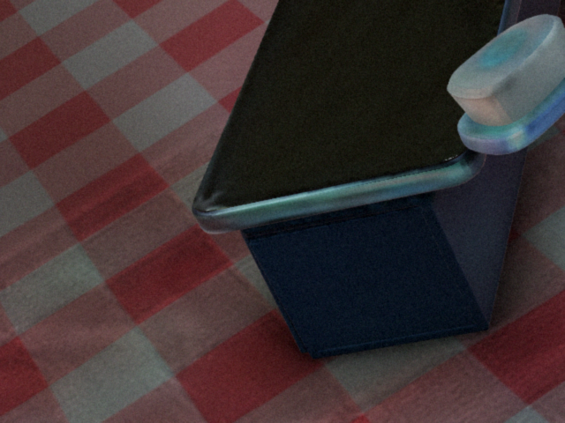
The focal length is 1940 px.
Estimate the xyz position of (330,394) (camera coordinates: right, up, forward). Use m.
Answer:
(0.012, -0.045, 0.481)

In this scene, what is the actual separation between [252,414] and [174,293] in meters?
0.07

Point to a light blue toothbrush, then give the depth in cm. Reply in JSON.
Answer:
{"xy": [503, 115], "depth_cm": 34.6}

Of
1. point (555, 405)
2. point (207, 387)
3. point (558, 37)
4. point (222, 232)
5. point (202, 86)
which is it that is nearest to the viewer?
point (558, 37)

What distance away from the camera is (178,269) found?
556 mm

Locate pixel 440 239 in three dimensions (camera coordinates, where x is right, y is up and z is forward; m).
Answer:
(0.038, -0.007, 0.459)

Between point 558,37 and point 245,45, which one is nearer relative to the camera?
point 558,37

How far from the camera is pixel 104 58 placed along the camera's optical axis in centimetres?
68.5

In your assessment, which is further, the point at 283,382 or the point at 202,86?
the point at 202,86

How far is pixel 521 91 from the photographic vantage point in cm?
34.5

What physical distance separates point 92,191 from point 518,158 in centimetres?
15.5

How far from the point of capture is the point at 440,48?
0.48 metres

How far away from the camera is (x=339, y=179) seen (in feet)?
1.50

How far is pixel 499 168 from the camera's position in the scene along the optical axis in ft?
1.65

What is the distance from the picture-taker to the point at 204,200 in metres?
0.47

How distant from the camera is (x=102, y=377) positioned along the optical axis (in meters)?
0.53

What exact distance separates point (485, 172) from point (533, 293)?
35 millimetres

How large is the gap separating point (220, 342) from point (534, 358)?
0.317 ft
